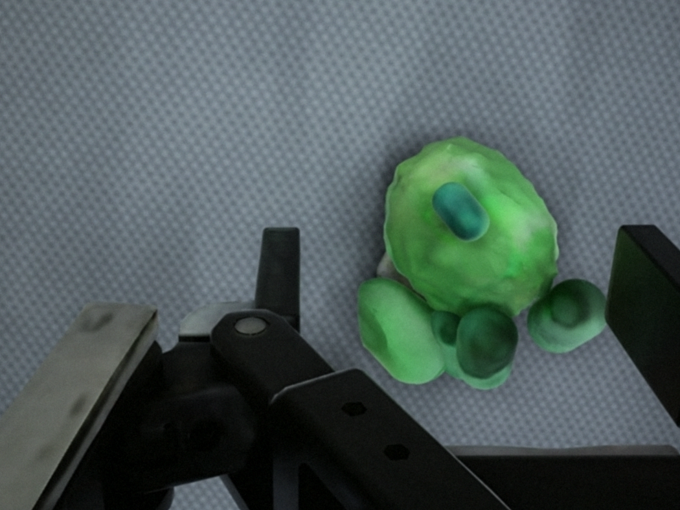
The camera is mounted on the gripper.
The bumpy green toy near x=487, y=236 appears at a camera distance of 0.177 m.
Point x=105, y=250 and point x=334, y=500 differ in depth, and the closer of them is point x=334, y=500.
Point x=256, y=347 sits 0.116 m from the camera.
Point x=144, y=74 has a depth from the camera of 0.196 m.
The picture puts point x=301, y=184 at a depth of 0.205 m.
